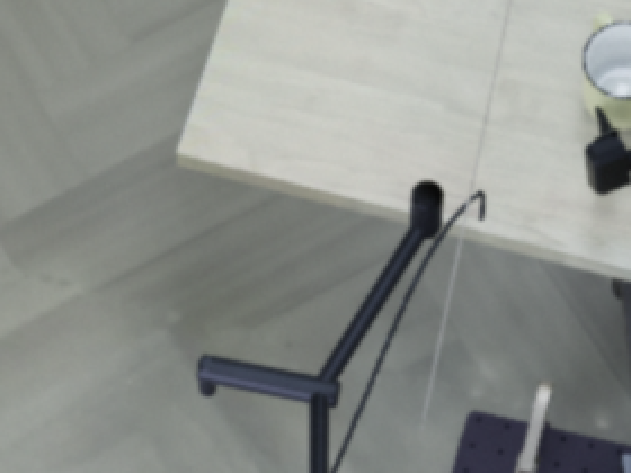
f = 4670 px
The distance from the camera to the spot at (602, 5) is 5.17 m.
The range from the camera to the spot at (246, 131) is 5.10 m.
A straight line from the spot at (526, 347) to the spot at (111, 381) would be 0.51 m long.
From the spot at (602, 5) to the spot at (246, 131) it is 0.42 m.
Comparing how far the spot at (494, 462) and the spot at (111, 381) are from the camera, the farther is the spot at (111, 381).
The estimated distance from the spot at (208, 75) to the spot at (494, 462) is 0.59 m.
